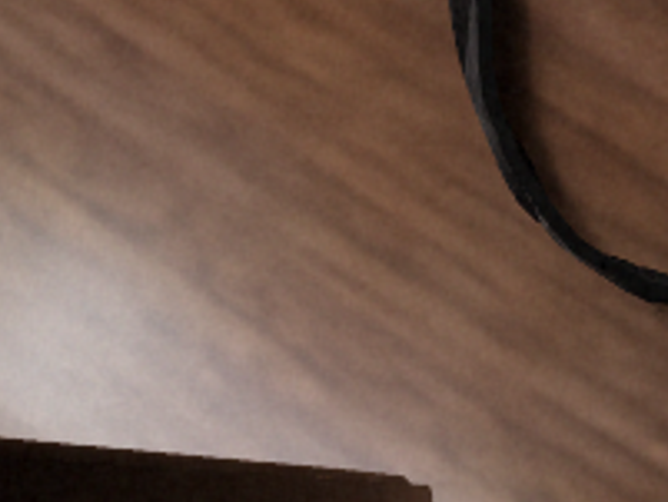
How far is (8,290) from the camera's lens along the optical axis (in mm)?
170

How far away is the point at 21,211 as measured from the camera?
0.171m

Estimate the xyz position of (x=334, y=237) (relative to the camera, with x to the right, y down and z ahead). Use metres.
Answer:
(0.000, -0.001, 0.166)

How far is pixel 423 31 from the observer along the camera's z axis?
16.8cm

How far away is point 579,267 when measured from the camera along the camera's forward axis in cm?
16.2

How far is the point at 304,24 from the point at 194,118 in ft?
0.045

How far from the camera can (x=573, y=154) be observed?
0.163 m

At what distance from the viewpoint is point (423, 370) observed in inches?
6.39

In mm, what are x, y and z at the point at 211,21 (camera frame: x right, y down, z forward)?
(-12, -22, 171)

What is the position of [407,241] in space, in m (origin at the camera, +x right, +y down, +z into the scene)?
(0.007, -0.001, 0.165)

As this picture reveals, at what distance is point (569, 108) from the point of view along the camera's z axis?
0.164m

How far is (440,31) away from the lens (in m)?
0.167

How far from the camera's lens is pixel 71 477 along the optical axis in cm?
3.7
